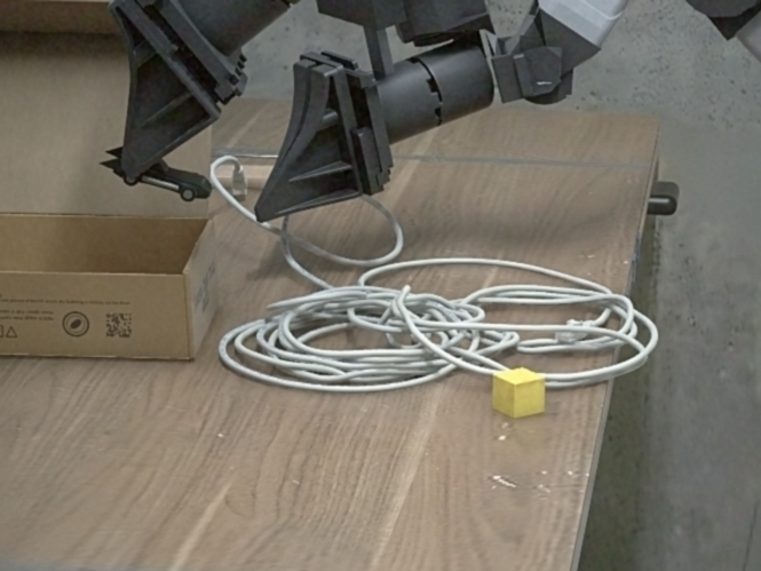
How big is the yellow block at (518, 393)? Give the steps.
Real size ~ 3.4 cm
Edge pixels: (493, 393), (544, 393)
Size in the image = 544 - 493 = 51 px
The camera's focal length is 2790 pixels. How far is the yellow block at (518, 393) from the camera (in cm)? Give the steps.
Depth = focal length * real size / size in the image = 2790 * 3.4 / 51 = 186.0 cm
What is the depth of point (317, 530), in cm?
161.2
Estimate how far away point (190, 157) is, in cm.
202.9
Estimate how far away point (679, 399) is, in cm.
280.1
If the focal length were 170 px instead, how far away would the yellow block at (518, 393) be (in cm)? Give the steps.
Depth = focal length * real size / size in the image = 170 * 3.4 / 51 = 11.3 cm
